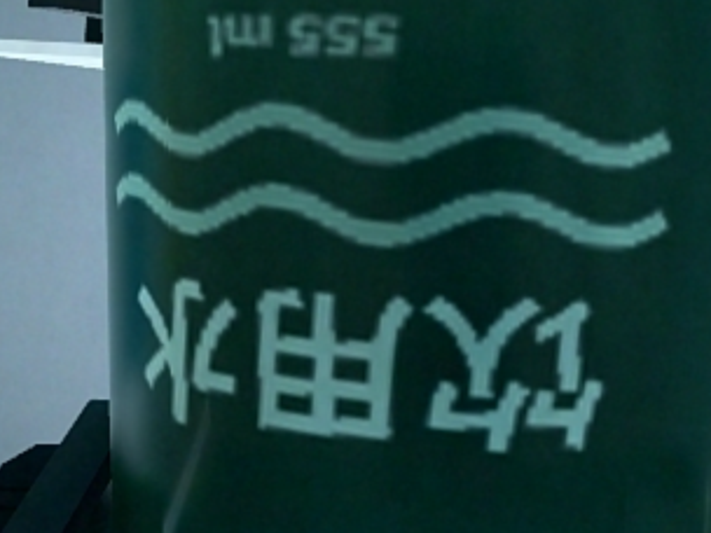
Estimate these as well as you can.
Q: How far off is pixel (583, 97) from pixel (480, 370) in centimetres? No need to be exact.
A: 2 centimetres.
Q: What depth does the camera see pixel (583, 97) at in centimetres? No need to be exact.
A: 11 centimetres.
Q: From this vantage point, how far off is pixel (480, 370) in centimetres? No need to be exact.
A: 11 centimetres.
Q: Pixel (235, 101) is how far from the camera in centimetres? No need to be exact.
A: 11 centimetres.
